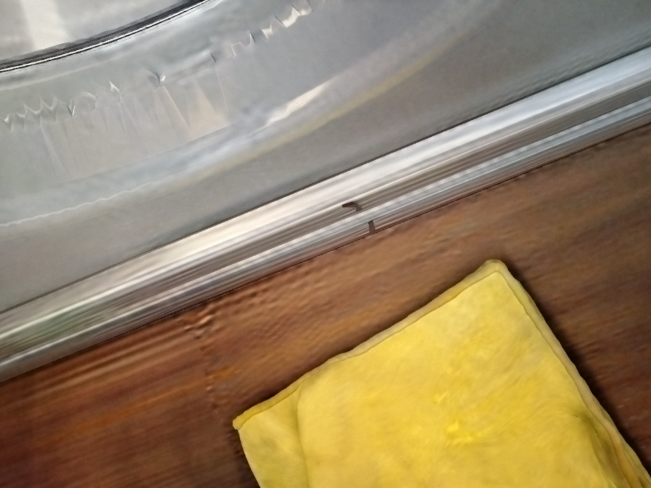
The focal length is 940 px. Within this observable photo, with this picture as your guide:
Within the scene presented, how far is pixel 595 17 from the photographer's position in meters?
0.245

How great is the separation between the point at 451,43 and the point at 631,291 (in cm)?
11.5

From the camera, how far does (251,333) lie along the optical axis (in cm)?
31.7

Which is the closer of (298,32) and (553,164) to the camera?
(298,32)

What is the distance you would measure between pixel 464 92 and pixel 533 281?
0.076 metres

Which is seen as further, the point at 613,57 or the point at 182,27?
the point at 613,57

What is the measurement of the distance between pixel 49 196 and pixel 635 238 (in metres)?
0.182

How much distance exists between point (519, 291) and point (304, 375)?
0.074 meters

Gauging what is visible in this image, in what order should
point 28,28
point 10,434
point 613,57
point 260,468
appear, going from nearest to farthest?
1. point 28,28
2. point 613,57
3. point 260,468
4. point 10,434

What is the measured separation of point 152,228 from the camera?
0.894ft

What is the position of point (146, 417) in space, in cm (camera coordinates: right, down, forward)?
(-6.1, 5.9, 31.6)

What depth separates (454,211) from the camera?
31.5 cm

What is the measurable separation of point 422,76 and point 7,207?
0.365 ft

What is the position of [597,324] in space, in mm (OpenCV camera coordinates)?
(86, 26, 298)

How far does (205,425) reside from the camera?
0.312 m

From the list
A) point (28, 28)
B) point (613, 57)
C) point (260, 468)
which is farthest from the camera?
point (260, 468)

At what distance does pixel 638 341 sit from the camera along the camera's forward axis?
11.60 inches

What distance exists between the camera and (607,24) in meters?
0.252

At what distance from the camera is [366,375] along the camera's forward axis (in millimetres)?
299

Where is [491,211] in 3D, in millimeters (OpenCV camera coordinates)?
(55, -11, 313)

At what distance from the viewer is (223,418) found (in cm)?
31.2

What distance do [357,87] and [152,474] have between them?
0.500 feet

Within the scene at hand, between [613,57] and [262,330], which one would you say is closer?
[613,57]
